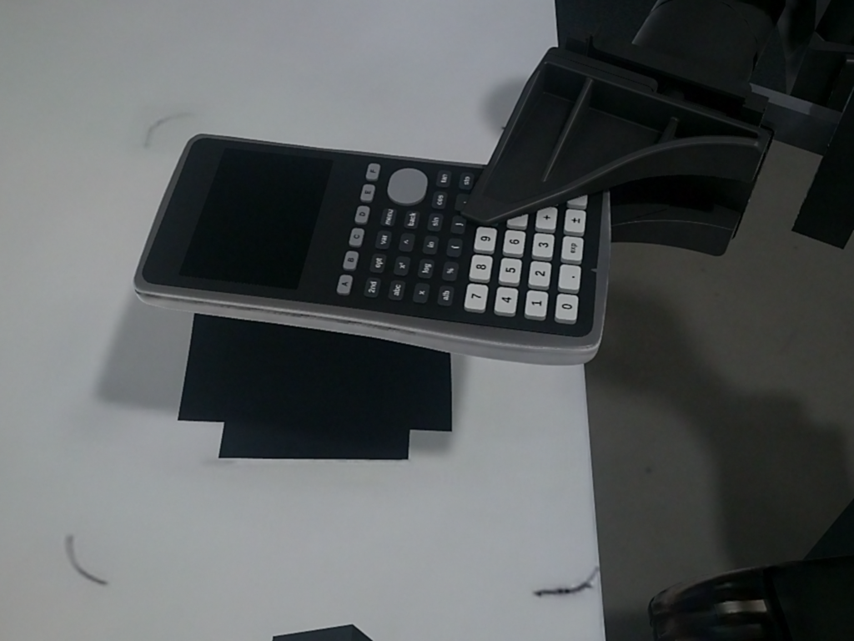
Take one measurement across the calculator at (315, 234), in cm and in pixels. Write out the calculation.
Real size ≈ 18.6 cm
Edges: (157, 210), (608, 280)
Size in the image = √((608 - 157)² + (280 - 210)²) = 456 px
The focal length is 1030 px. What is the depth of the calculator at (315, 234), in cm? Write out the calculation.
Distance from the camera = focal length × real size / size in the image = 1030 × 18.6 / 456 = 42.0 cm
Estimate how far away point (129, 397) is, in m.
0.576
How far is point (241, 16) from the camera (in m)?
0.761
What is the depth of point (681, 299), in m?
1.556
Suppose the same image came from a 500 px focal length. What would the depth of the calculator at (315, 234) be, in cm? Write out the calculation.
Distance from the camera = focal length × real size / size in the image = 500 × 18.6 / 456 = 20.4 cm
